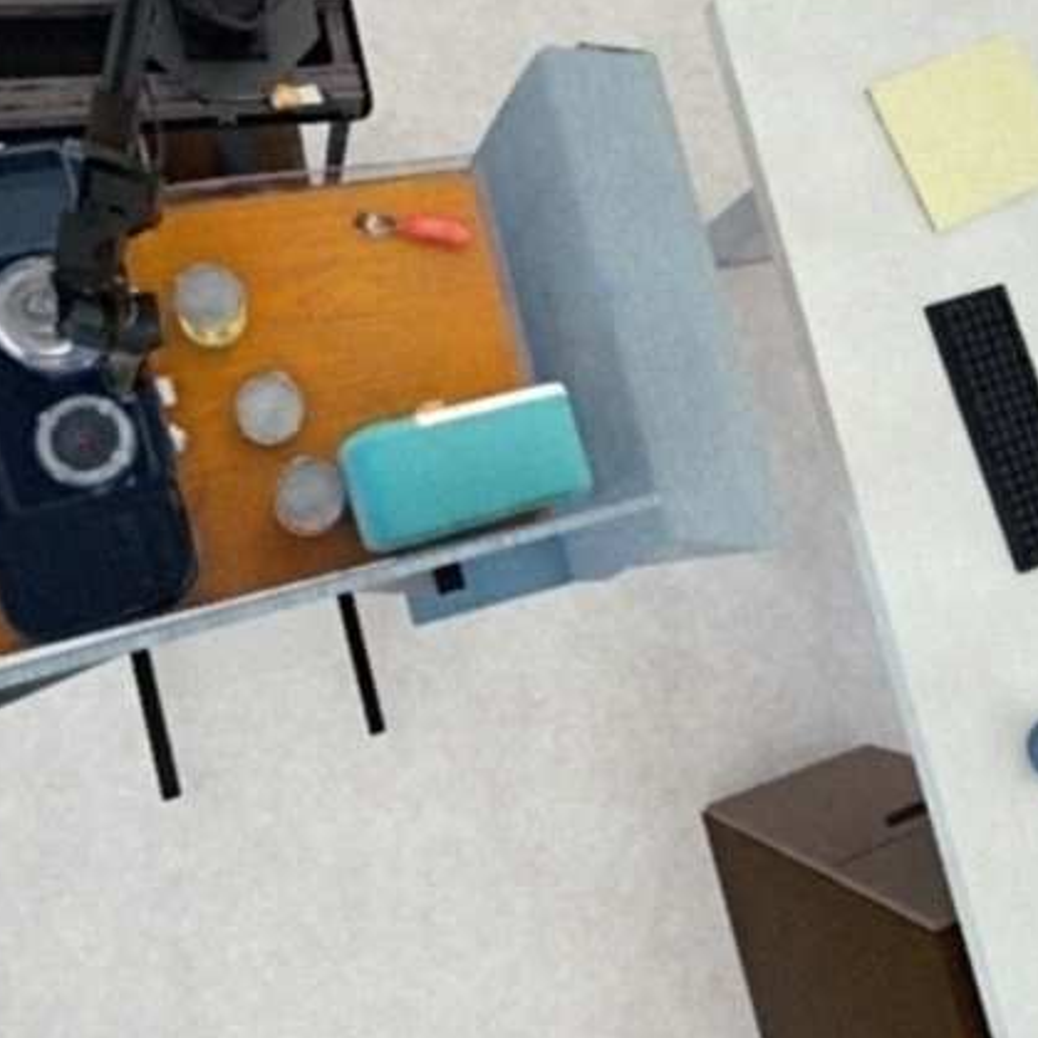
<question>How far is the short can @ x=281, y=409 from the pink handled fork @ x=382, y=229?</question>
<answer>Somewhere around 240mm.</answer>
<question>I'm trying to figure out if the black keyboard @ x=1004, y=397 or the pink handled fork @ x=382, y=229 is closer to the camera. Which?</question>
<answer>Going with the pink handled fork.</answer>
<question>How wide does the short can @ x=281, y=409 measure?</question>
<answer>That'd be about 68mm.</answer>
